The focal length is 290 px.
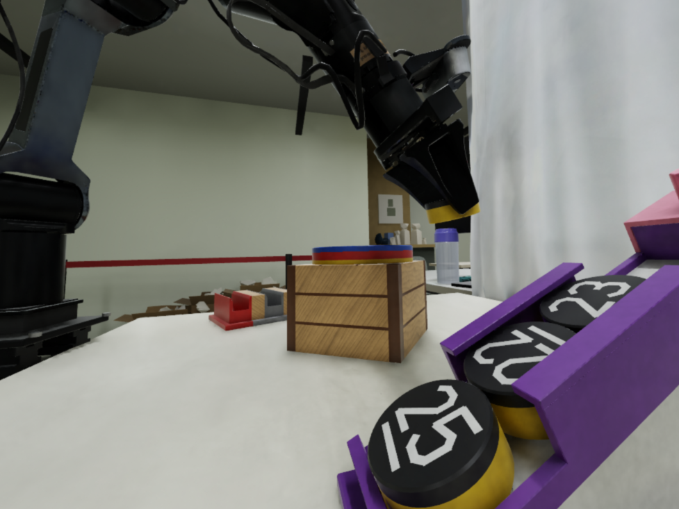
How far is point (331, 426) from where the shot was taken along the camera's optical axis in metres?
0.20

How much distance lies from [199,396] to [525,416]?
0.779 feet

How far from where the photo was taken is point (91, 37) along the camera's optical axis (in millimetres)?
368

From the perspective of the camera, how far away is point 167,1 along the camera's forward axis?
0.35 m

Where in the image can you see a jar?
(450, 269)

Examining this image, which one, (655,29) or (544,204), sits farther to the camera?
(544,204)

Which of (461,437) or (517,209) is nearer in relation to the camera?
(461,437)

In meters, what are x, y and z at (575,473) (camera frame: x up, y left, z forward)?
(-0.068, -0.076, 0.088)

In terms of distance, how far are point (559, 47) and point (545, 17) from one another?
7.8 centimetres

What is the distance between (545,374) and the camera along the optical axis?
0.09m

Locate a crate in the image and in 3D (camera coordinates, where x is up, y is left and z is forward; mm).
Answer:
[390,321], at (-64, -57, 292)

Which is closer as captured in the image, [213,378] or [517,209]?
[213,378]

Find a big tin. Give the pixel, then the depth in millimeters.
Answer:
[345, 256], 320 millimeters

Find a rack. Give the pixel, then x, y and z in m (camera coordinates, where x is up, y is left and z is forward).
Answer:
(258, 310), at (-0.082, 0.115, 0.500)

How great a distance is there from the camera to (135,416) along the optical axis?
23.6cm

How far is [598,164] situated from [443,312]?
1.100 ft

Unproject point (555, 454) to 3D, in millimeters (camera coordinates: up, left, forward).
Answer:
(-64, -72, 91)

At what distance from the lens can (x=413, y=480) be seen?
0.10m

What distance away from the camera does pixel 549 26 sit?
432 millimetres

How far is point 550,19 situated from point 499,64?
0.12 m

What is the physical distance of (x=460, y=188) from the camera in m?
0.23

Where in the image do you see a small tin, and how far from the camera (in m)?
(461, 464), 0.090 m
